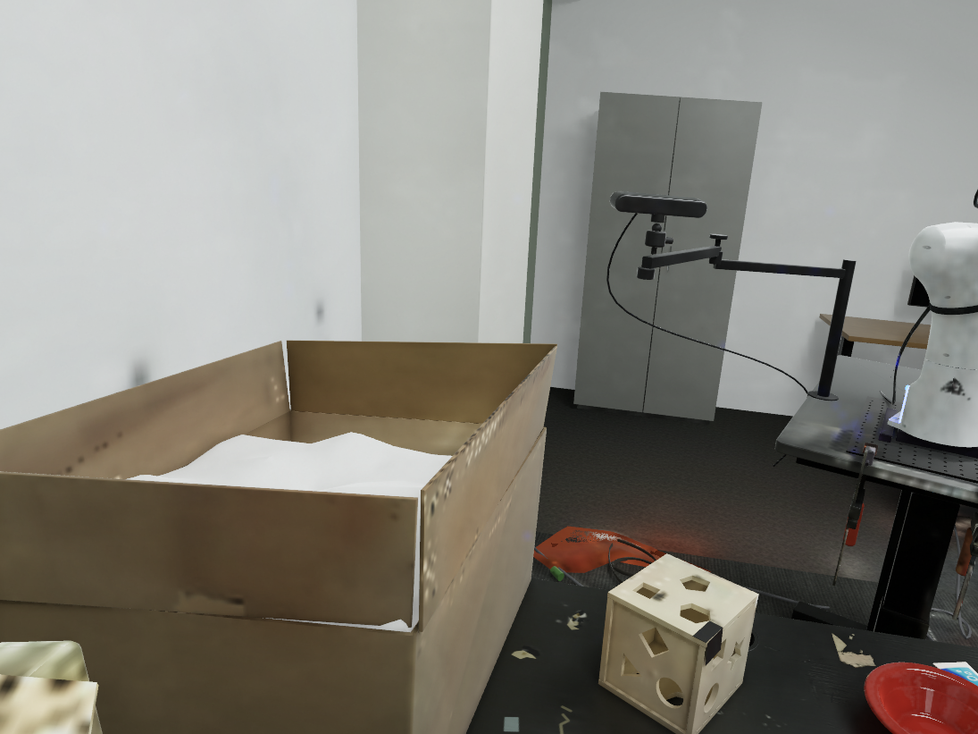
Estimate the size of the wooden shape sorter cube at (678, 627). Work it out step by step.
Actual size ≈ 19.4 cm
Edge pixels: (642, 712), (704, 570)
Size in pixels = √((704 - 642)² + (712 - 570)²) = 155 px
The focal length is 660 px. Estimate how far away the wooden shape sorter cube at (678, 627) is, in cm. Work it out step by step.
Distance = focal length × actual size / size in pixels = 660 × 19.4 / 155 = 82.6 cm
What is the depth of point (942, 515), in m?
1.189
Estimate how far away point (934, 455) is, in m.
1.219
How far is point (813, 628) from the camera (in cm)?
101.6
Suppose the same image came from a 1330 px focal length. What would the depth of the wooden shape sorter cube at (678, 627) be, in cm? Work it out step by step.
Distance = focal length × actual size / size in pixels = 1330 × 19.4 / 155 = 166.5 cm
